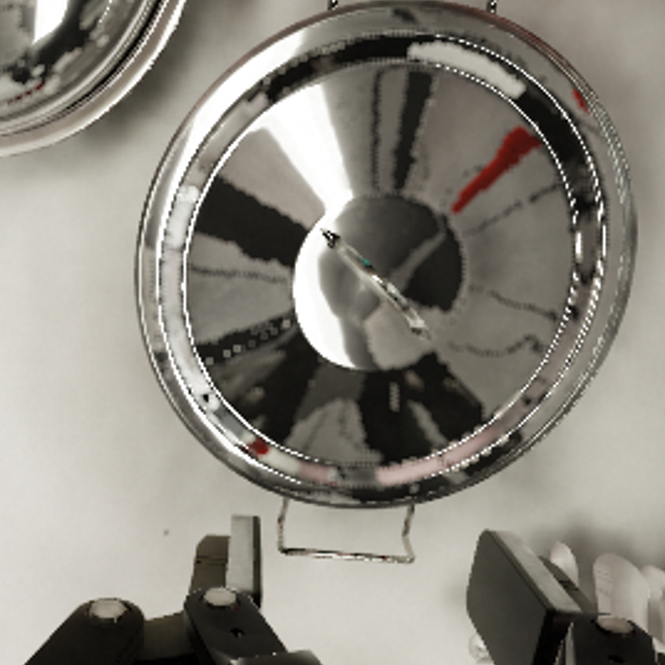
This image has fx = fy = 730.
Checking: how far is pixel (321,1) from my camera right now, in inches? It's about 7.3 inches away.
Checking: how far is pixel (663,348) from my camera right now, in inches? It's about 8.3 inches away.
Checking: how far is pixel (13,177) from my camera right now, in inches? It's about 7.1 inches away.
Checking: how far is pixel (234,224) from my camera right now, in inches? It's about 6.1 inches away.
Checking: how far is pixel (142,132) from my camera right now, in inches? It's about 7.3 inches away.
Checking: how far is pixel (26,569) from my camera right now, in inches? It's about 7.8 inches away.
